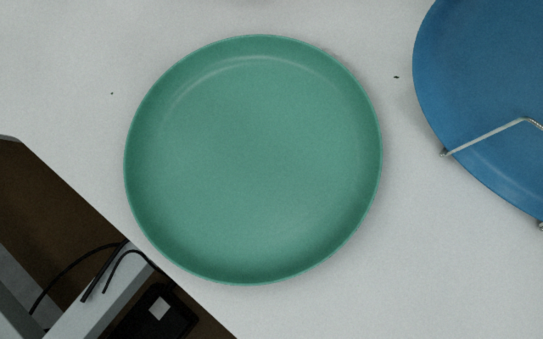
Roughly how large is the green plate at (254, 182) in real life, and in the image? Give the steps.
True size ~ 20.1 cm
Edges: (160, 252), (346, 67)
Apparent size = sqrt((346 - 160)**2 + (252 - 67)**2) = 262 px
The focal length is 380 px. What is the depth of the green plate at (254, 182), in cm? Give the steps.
Distance = focal length * true size / apparent size = 380 * 20.1 / 262 = 29.2 cm
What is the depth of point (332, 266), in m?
0.283
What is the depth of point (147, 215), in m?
0.296
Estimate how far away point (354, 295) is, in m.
0.276
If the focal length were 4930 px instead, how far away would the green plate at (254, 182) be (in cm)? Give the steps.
Distance = focal length * true size / apparent size = 4930 * 20.1 / 262 = 378.2 cm
